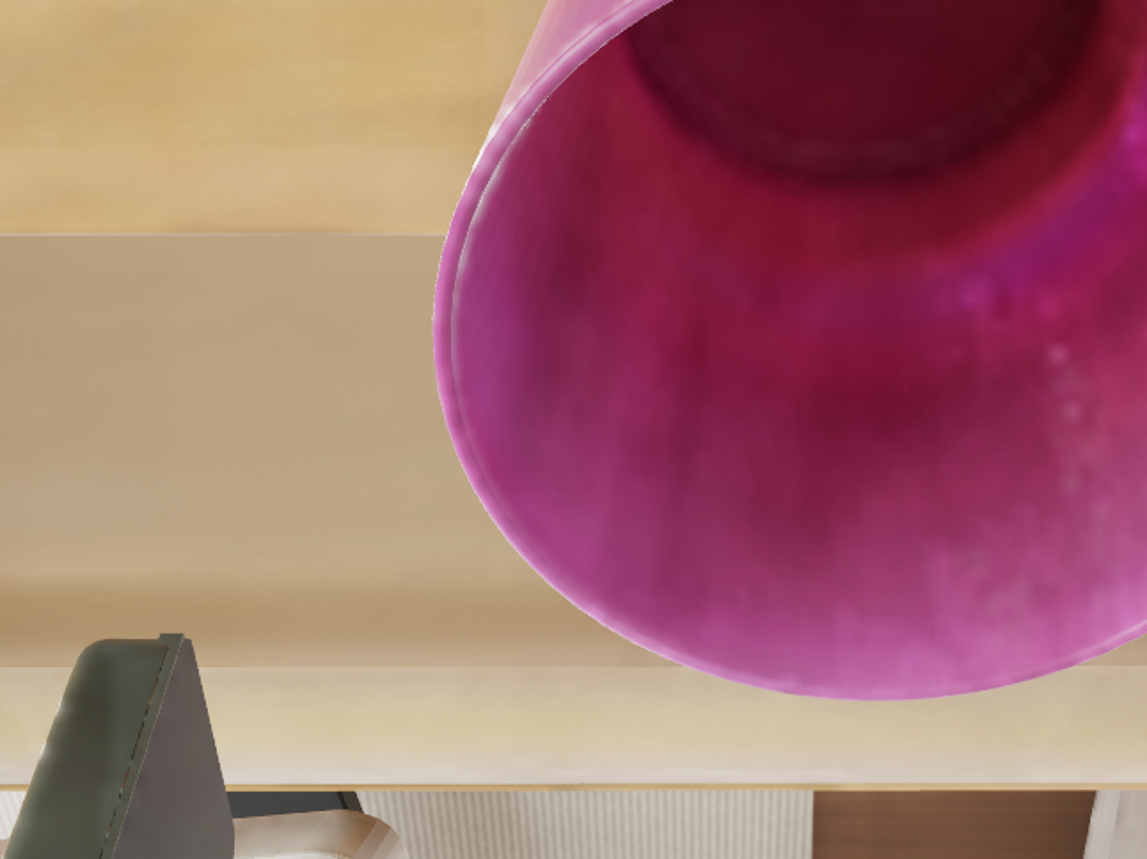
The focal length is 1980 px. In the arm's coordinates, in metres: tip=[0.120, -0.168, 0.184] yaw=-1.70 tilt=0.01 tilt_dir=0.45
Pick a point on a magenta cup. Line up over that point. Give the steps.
Magenta cup: at (1067, 419)
Spot straight below the gripper: (795, 26)
Error right in the picture ~ 0.027 m
Error up in the picture ~ -0.019 m
Picture right, in the arm's axes = (cos(yaw), sin(yaw)) = (cos(-1.70), sin(-1.70)) = (-0.129, -0.992)
Picture up, in the arm's axes = (-sin(yaw), cos(yaw)) = (0.992, -0.129)
Move = error right * picture right + error up * picture up = 0.027 * (-0.129, -0.992) + (-0.019) * (0.992, -0.129) = (-0.022, -0.024) m
Target = tip + move = (0.120, -0.168) + (-0.022, -0.024) = (0.098, -0.192) m
Length of the move = sqrt((-0.022)**2 + (-0.024)**2) = 0.033 m
Lined up to begin with (within 0.02 m)? 0.033 >= 0.02, so no
